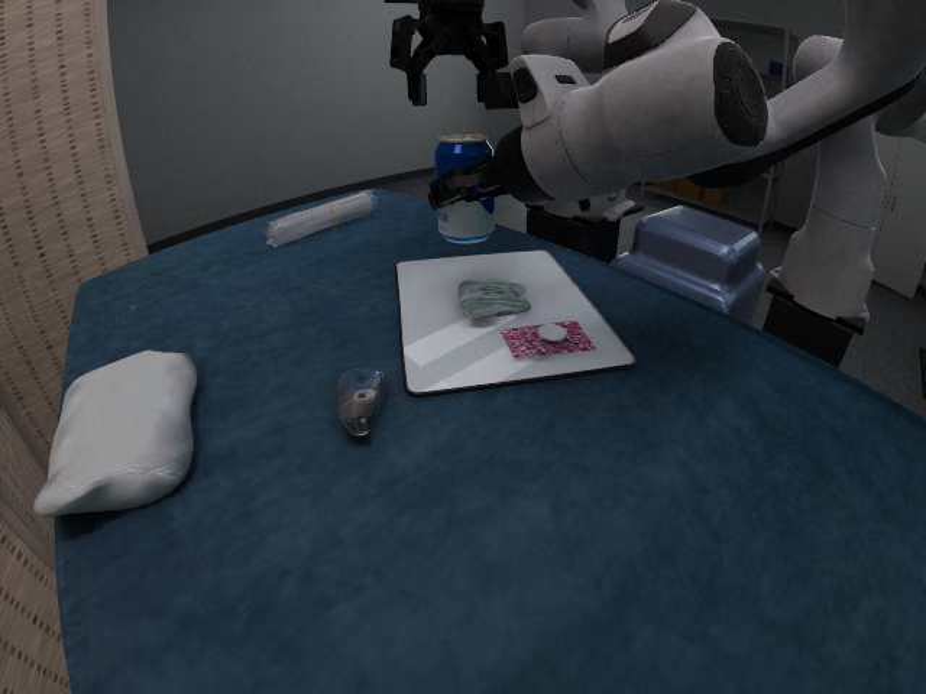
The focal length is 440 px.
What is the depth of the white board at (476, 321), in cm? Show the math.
Physical size ≈ 22.6 cm
Edge pixels: (399, 330), (595, 308)
Size in the image = √((595 − 399)² + (330 − 308)²) = 197 px
Distance from the camera = focal length × physical size ÷ size in the image = 440 × 22.6 ÷ 197 = 50.5 cm
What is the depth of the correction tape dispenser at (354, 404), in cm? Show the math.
Physical size ≈ 3.6 cm
Edge pixels: (337, 404), (380, 404)
Size in the image = 380 − 337 = 43 px
Distance from the camera = focal length × physical size ÷ size in the image = 440 × 3.6 ÷ 43 = 36.8 cm
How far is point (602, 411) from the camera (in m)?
0.363
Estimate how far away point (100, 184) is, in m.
0.693
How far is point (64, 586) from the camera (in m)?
0.197
